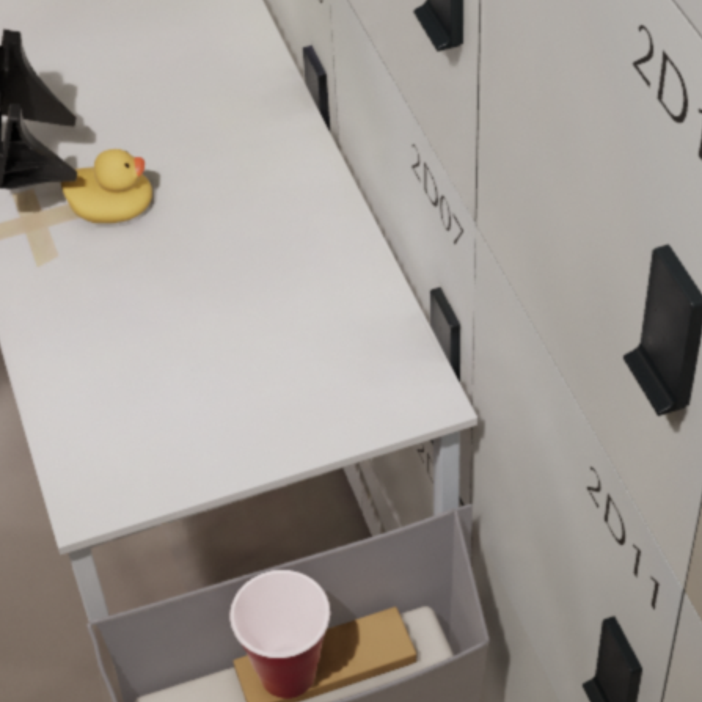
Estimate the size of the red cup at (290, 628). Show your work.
Real size ≈ 8.8 cm
Endpoints: (246, 653), (329, 607)
Size in the image = √((329 − 246)² + (653 − 607)²) = 95 px
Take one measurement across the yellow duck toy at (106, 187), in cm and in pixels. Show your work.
Real size ≈ 8.6 cm
Endpoints: (66, 199), (145, 177)
Size in the image = √((145 − 66)² + (199 − 177)²) = 82 px
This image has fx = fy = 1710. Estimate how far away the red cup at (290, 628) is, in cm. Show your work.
Distance = focal length × real size ÷ size in the image = 1710 × 8.8 ÷ 95 = 158.4 cm
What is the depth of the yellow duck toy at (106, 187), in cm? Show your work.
Distance = focal length × real size ÷ size in the image = 1710 × 8.6 ÷ 82 = 179.3 cm
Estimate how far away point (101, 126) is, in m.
1.858
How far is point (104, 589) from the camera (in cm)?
236.0
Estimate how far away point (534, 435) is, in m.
1.448
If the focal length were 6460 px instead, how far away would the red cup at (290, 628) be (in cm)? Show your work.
Distance = focal length × real size ÷ size in the image = 6460 × 8.8 ÷ 95 = 598.4 cm
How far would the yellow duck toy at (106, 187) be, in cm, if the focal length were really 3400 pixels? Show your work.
Distance = focal length × real size ÷ size in the image = 3400 × 8.6 ÷ 82 = 356.6 cm
